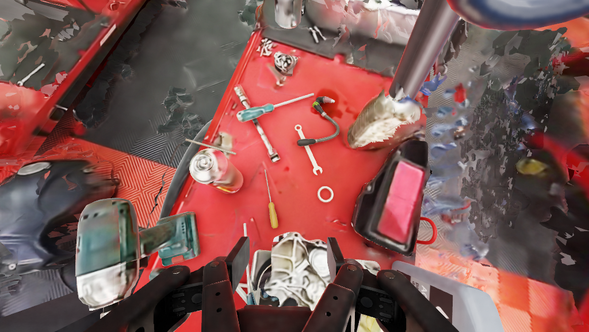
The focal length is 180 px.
**How far should you strafe to line up with the green cordless drill at (117, 231) (inches)?**
Left: 8.8 inches.

**Is the silver can left or right of the robot hand?**
Left.

**Exercise: find the lateral displacement from the fingertips to the green handled screwdriver at (240, 117). (Unit: inches)**
Left: 5.6 inches.

